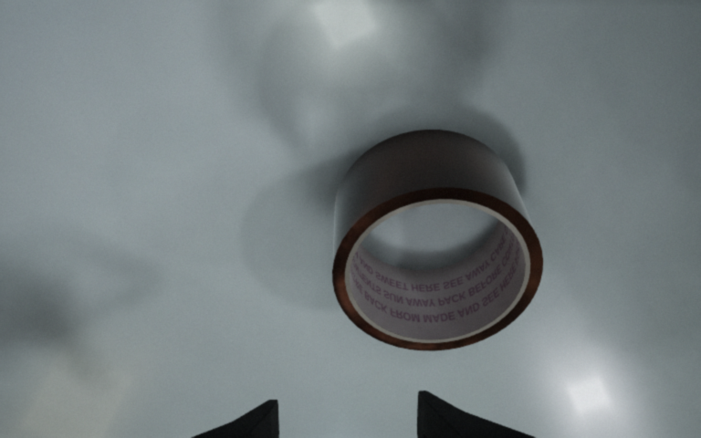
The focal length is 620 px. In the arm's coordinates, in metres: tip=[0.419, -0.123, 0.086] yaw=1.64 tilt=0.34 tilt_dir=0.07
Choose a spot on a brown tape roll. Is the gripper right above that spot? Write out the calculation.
Brown tape roll: at (483, 295)
Going straight down, the gripper lands at: (348, 266)
Error right in the image ≈ 0.062 m
Error up in the image ≈ -0.030 m
Image right, in the arm's axes = (cos(yaw), sin(yaw)) = (cos(1.64), sin(1.64)) = (-0.069, 0.998)
Image up, in the arm's axes = (-sin(yaw), cos(yaw)) = (-0.998, -0.069)
Move = error right × image right + error up × image up = 0.062 × (-0.069, 0.998) + (-0.030) × (-0.998, -0.069) = (0.026, 0.064) m
New position = tip + move = (0.419, -0.123) + (0.026, 0.064) = (0.445, -0.059) m
Length of the move = √(0.026² + 0.064²) = 0.069 m
Lined up (within 0.02 m)? 0.069 ≥ 0.02, so no
